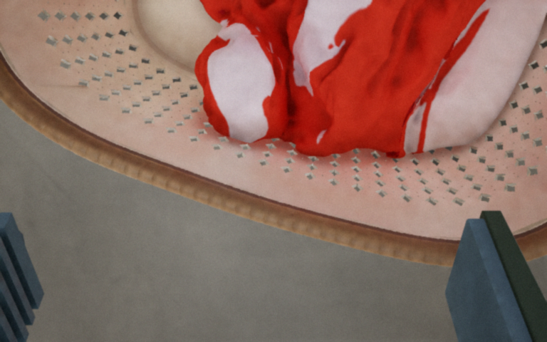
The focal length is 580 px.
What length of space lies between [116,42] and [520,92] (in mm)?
242

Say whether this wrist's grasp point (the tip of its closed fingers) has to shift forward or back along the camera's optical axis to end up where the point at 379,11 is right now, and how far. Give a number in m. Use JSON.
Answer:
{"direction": "forward", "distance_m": 0.156}

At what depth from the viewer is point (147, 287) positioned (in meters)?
0.433

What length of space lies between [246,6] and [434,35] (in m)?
0.105

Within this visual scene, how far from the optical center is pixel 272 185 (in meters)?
0.270

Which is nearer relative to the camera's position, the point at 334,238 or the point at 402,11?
the point at 334,238

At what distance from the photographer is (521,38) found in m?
0.333

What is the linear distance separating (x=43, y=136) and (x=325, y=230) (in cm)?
25.5

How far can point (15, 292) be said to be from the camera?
111 mm

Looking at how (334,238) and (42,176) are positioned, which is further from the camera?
(42,176)

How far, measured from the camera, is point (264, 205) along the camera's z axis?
249 millimetres

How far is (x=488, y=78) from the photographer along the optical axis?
0.340 meters

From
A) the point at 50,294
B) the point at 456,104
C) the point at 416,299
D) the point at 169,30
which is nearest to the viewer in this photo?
the point at 456,104

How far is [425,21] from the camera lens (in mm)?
298

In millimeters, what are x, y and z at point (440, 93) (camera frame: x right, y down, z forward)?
(100, -46, 348)

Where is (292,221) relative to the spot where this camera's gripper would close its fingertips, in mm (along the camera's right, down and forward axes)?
(15, 4, 130)

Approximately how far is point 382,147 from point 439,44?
0.072m

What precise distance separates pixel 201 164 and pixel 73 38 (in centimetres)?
11.1

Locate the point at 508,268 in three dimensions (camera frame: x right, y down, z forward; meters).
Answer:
(0.040, 0.016, 0.098)

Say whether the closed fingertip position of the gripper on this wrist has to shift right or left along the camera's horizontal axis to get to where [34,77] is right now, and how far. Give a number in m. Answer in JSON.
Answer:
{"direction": "left", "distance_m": 0.102}

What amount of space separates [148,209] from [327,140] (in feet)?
0.534

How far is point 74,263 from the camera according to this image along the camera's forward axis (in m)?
0.434

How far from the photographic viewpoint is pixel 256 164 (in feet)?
0.949

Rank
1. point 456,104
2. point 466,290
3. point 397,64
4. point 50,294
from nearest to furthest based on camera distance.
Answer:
point 466,290
point 397,64
point 456,104
point 50,294

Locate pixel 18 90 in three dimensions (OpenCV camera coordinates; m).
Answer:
(-0.109, -0.034, 0.248)

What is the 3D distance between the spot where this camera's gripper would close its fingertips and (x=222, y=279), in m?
0.317

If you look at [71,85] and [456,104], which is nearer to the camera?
[71,85]
